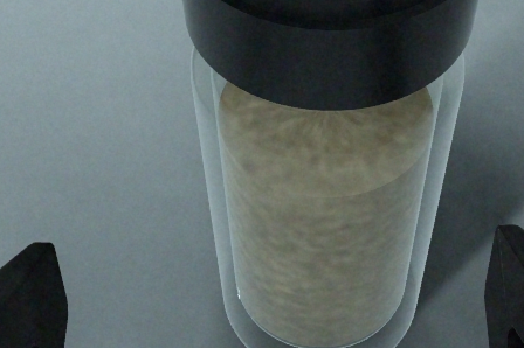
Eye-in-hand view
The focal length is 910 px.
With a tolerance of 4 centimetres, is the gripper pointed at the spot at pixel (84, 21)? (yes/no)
no

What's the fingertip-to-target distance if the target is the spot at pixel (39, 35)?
It's 12.3 centimetres.

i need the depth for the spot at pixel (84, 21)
The camera is 22.8 centimetres from the spot at pixel (84, 21).

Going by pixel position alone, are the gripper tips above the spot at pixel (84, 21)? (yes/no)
No.

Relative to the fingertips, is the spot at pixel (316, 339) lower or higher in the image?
In the image, the spot at pixel (316, 339) appears lower than the fingertips.

